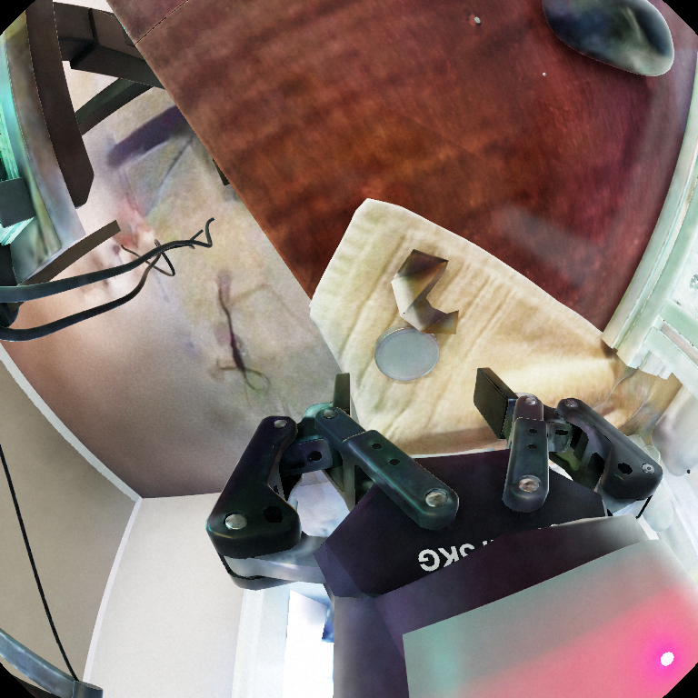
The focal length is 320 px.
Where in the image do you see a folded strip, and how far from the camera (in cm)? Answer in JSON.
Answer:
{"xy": [426, 268], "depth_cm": 17.3}

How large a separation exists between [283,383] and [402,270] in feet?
3.660

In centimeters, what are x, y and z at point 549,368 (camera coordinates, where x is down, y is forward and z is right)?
(1.5, 21.3, 15.2)

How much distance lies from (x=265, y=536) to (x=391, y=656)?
43mm

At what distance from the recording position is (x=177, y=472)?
1647 mm

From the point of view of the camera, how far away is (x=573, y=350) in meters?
0.210

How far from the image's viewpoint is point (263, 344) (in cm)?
113.3

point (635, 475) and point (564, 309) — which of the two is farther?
point (564, 309)

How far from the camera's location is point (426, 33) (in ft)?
0.343

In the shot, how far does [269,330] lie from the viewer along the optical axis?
1099mm

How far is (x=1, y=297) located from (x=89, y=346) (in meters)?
1.331

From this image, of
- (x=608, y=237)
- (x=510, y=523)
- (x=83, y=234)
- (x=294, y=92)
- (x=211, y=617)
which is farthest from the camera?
(x=211, y=617)

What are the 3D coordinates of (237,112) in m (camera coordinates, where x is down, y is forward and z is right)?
(-0.123, 0.130, -0.058)

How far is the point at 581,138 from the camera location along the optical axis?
12.9 cm

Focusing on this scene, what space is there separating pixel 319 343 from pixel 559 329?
0.964m

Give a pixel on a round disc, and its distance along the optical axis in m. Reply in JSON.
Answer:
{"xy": [406, 344], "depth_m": 0.201}

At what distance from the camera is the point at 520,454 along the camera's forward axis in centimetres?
8.2

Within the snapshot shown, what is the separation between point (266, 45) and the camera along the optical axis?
0.357 ft

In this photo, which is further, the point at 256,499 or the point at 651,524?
the point at 651,524
